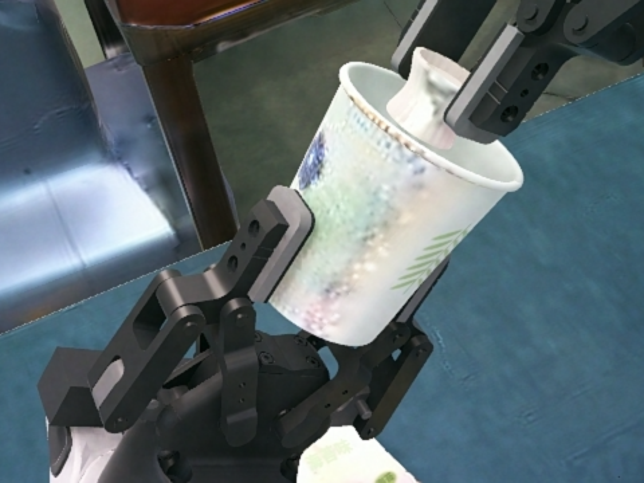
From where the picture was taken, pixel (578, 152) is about 0.891 meters away.
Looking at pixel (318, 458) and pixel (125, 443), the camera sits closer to pixel (125, 443).
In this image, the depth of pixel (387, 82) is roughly 0.357 meters.
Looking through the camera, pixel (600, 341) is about 0.746 meters away.
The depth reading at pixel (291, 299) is 0.340 meters.
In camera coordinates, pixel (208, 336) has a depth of 0.357 meters.
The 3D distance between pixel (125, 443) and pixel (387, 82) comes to 0.180 meters.
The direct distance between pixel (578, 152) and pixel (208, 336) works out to 0.616 meters.
